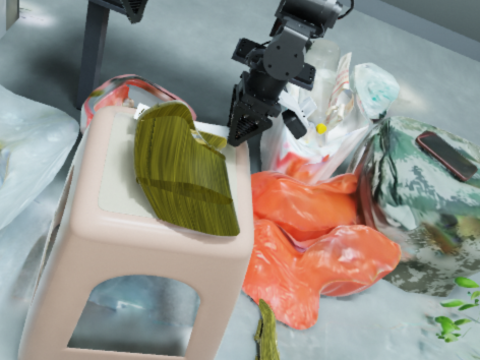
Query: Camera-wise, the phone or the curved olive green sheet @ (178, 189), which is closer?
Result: The curved olive green sheet.
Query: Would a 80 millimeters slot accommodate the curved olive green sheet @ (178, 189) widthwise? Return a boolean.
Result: False
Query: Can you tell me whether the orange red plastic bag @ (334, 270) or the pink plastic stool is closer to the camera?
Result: The pink plastic stool.
